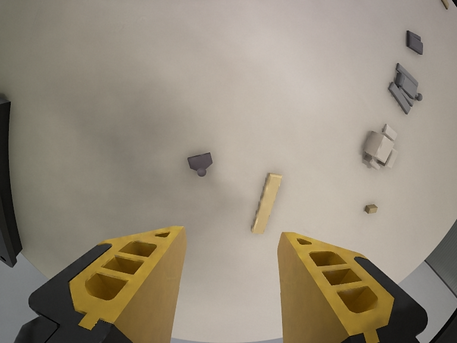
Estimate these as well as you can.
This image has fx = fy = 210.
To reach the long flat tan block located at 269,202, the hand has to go right.
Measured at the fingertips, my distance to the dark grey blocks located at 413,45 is 210 mm.
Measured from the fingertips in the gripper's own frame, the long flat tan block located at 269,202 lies 26 mm to the right, 23 mm down and 58 mm forward.
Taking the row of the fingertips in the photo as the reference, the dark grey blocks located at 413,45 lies above it.
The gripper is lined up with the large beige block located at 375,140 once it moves 110 mm to the right and 27 mm up.
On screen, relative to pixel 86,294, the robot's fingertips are higher.
